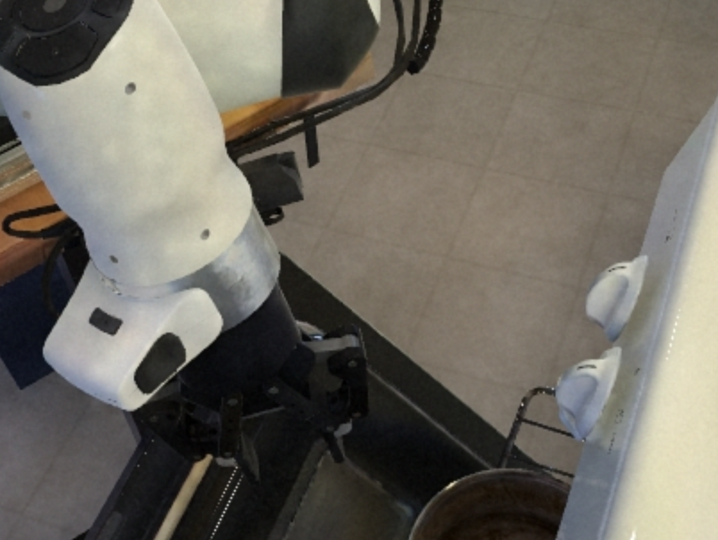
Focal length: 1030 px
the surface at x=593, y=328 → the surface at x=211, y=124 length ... 1.318m
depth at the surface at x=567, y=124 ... 2.014m
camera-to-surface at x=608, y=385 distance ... 0.597m
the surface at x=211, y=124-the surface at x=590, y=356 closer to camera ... the surface at x=211, y=124
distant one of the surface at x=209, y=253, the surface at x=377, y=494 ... the surface at x=377, y=494
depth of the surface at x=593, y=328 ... 1.700m
